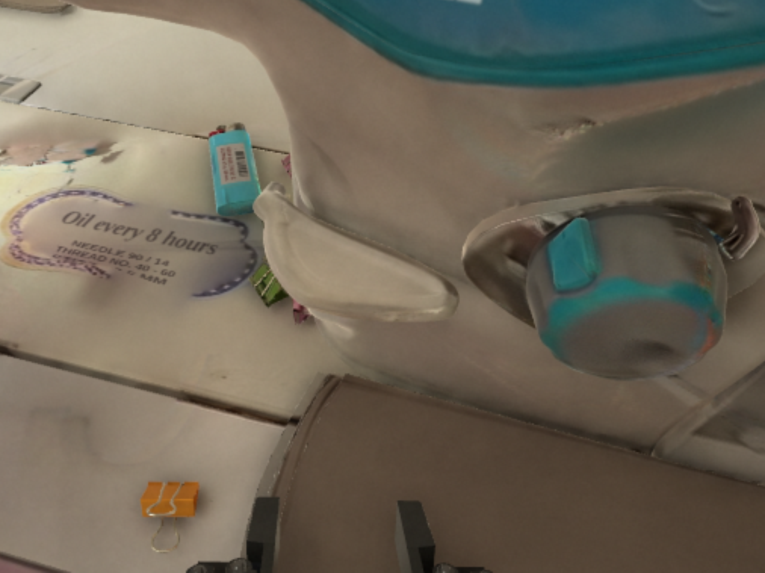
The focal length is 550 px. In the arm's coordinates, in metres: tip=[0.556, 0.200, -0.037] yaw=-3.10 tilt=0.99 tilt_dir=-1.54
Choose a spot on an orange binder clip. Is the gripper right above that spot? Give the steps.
Orange binder clip: at (185, 498)
Spot straight below the gripper: (332, 552)
Gap right in the picture: about -0.054 m
Gap up in the picture: about 0.016 m
Picture right, in the arm's axes = (cos(yaw), sin(yaw)) = (cos(-3.10), sin(-3.10)) = (-0.999, -0.042)
Picture up, in the arm's axes = (-sin(yaw), cos(yaw)) = (0.042, -0.999)
Move = gap right * picture right + gap up * picture up = -0.054 * (-0.999, -0.042) + 0.016 * (0.042, -0.999) = (0.055, -0.014) m
Goal = tip + move = (0.556, 0.200) + (0.055, -0.014) = (0.611, 0.186) m
Length of the move = sqrt(0.055^2 + (-0.014)^2) = 0.057 m
Lined up (within 0.02 m)? 0.057 >= 0.02, so no
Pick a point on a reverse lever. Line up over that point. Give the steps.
Reverse lever: at (328, 256)
Spot straight below the gripper: (332, 552)
Gap right in the picture: about -0.008 m
Gap up in the picture: about 0.058 m
Picture right, in the arm's axes = (cos(yaw), sin(yaw)) = (cos(-3.10), sin(-3.10)) = (-0.999, -0.042)
Picture up, in the arm's axes = (-sin(yaw), cos(yaw)) = (0.042, -0.999)
Move = gap right * picture right + gap up * picture up = -0.008 * (-0.999, -0.042) + 0.058 * (0.042, -0.999) = (0.010, -0.058) m
Goal = tip + move = (0.556, 0.200) + (0.010, -0.058) = (0.566, 0.142) m
Length of the move = sqrt(0.010^2 + (-0.058)^2) = 0.059 m
Already lined up (within 0.02 m)? 0.059 >= 0.02, so no
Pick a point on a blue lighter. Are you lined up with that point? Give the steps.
Blue lighter: at (226, 162)
Spot straight below the gripper: (332, 552)
Gap right in the picture: about -0.065 m
Gap up in the picture: about 0.210 m
Picture right, in the arm's axes = (cos(yaw), sin(yaw)) = (cos(-3.10), sin(-3.10)) = (-0.999, -0.042)
Picture up, in the arm's axes = (-sin(yaw), cos(yaw)) = (0.042, -0.999)
Move = gap right * picture right + gap up * picture up = -0.065 * (-0.999, -0.042) + 0.210 * (0.042, -0.999) = (0.074, -0.207) m
Goal = tip + move = (0.556, 0.200) + (0.074, -0.207) = (0.630, -0.007) m
Length of the move = sqrt(0.074^2 + (-0.207)^2) = 0.220 m
Lined up (within 0.02 m)? 0.220 >= 0.02, so no
